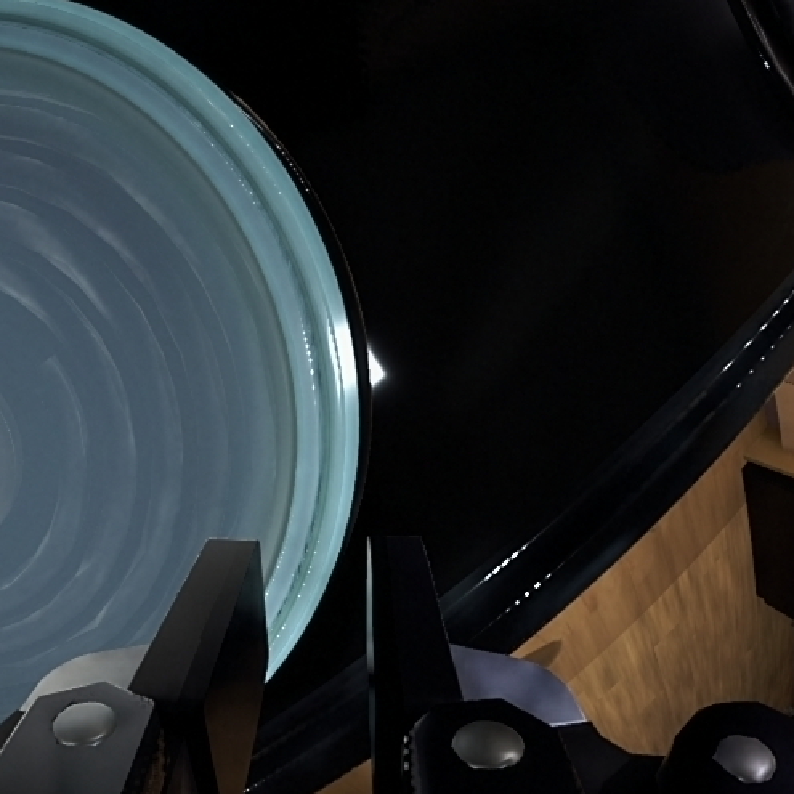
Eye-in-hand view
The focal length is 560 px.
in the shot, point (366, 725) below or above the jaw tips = Below.
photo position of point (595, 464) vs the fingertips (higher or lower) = Higher.
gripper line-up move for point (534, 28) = Right by 64 millimeters / up by 139 millimeters.
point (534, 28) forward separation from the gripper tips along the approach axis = 94 millimeters.
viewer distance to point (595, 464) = 186 millimeters.
